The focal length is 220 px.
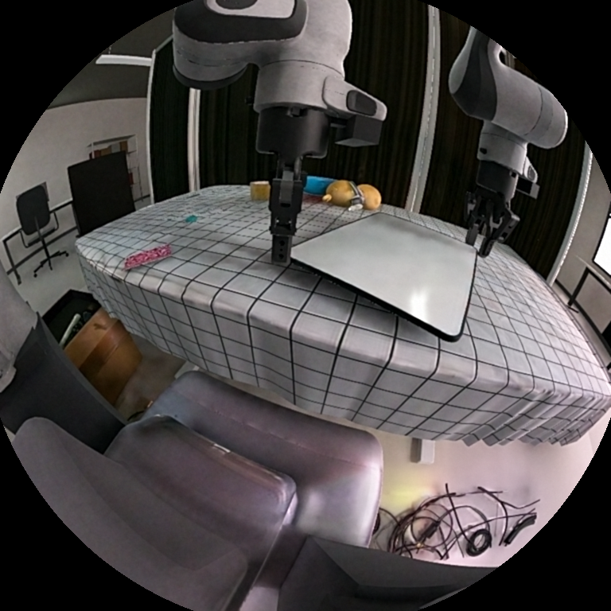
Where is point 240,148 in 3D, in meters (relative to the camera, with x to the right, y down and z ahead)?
(-0.301, -0.730, 0.835)

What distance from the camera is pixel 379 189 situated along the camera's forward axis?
793 mm

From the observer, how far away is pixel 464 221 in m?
0.853

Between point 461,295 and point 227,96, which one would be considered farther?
point 227,96

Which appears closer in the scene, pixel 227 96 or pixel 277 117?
pixel 277 117

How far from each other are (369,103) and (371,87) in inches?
30.69

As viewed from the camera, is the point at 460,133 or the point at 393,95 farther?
the point at 460,133

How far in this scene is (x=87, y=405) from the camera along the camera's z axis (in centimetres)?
19.4

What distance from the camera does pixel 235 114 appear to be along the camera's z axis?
0.735 meters

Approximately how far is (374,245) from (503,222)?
234 millimetres

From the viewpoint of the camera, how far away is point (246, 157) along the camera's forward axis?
858 mm

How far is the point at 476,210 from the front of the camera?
0.984 feet

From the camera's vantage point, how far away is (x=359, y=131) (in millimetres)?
153

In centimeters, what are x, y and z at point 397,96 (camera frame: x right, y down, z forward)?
(34.7, -78.9, 53.3)

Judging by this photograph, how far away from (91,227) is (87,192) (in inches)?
7.96

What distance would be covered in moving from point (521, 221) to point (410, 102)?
72.5 cm

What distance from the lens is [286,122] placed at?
0.152 meters

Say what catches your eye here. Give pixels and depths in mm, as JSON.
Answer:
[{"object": "playing card", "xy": [142, 260], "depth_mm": 290}, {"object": "yellow plush toy", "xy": [362, 195], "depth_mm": 569}, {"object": "whiteboard", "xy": [441, 263], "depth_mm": 269}]
